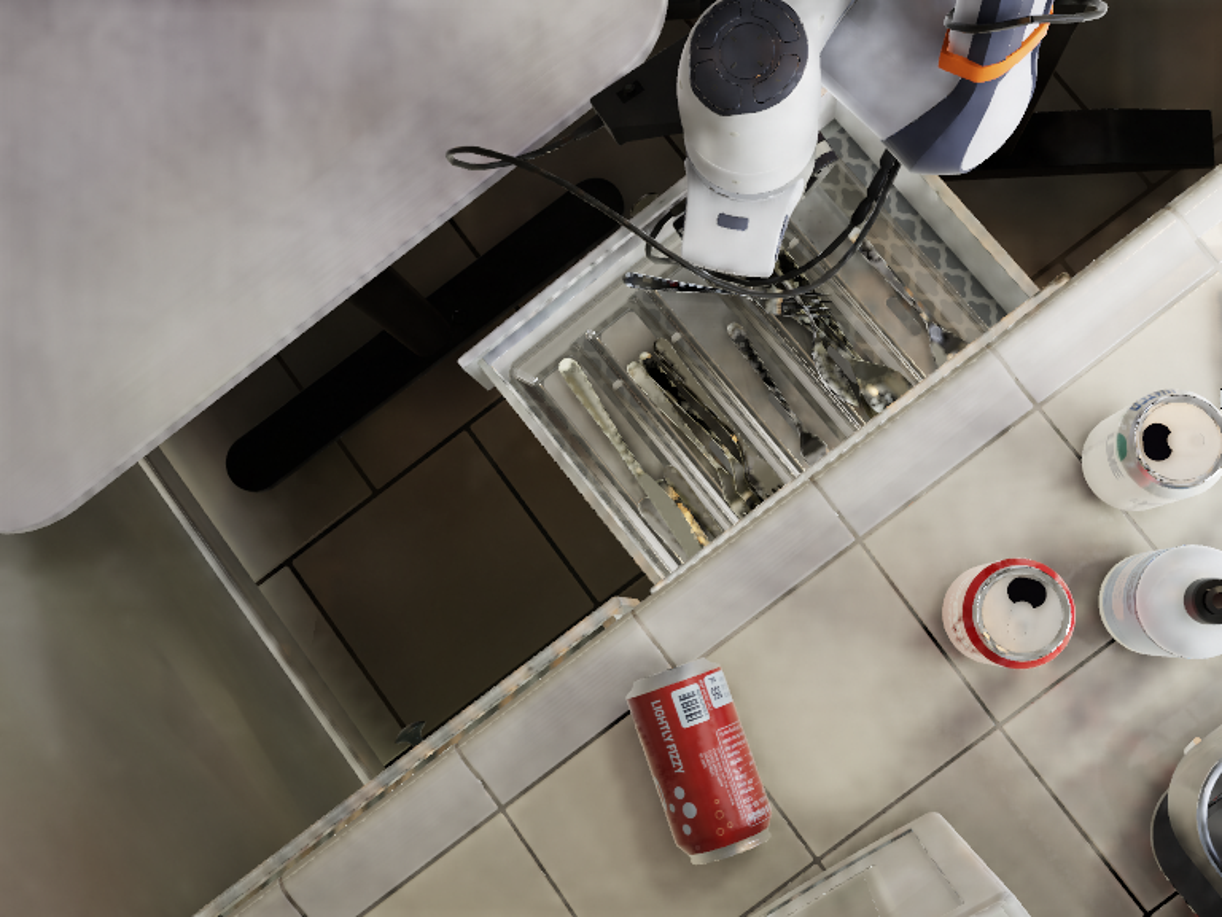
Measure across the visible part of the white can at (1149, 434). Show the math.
True size ≈ 6.5 cm
Edges: (1139, 398), (1169, 502)
Size in the image = √((1169 − 1139)² + (502 − 398)²) = 108 px
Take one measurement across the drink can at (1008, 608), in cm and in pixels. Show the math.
True size ≈ 6.4 cm
Edges: (1008, 559), (1008, 668)
Size in the image = 668 − 559 = 109 px
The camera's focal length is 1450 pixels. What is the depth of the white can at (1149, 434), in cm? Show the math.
Depth = focal length × true size ÷ size in the image = 1450 × 6.5 ÷ 108 = 87.3 cm
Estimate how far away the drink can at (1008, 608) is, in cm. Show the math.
Depth = focal length × true size ÷ size in the image = 1450 × 6.4 ÷ 109 = 85.1 cm
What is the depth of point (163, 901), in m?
1.19
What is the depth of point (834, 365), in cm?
121.7
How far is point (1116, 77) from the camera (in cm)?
192.2
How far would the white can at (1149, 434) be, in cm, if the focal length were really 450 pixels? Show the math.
Depth = focal length × true size ÷ size in the image = 450 × 6.5 ÷ 108 = 27.1 cm
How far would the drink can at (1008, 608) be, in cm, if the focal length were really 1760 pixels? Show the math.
Depth = focal length × true size ÷ size in the image = 1760 × 6.4 ÷ 109 = 103.3 cm
